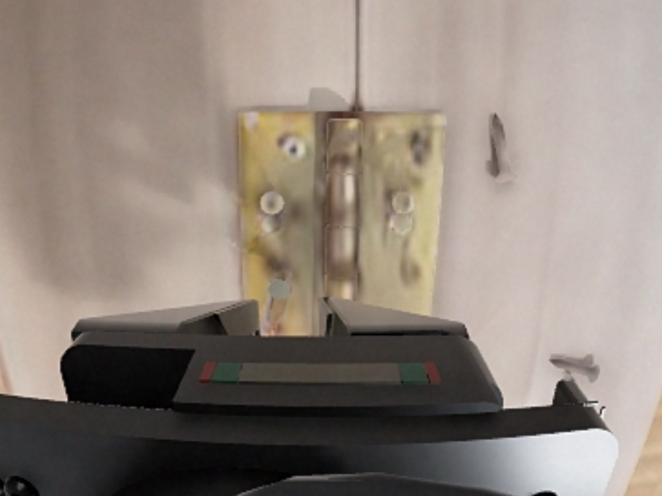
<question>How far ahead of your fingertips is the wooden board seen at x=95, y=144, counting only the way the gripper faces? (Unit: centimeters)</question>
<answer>4.5 centimeters in the pointing direction.</answer>
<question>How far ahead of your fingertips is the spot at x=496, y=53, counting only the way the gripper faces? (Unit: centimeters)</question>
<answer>4.7 centimeters in the pointing direction.</answer>
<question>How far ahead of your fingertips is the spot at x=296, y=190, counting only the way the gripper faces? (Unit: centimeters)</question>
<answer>4.3 centimeters in the pointing direction.</answer>
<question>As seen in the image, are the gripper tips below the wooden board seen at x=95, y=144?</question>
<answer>Yes.</answer>
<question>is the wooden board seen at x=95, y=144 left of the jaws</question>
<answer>Yes</answer>
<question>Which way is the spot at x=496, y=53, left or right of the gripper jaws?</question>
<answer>Looks like right.</answer>
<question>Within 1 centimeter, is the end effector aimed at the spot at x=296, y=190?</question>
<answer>No</answer>
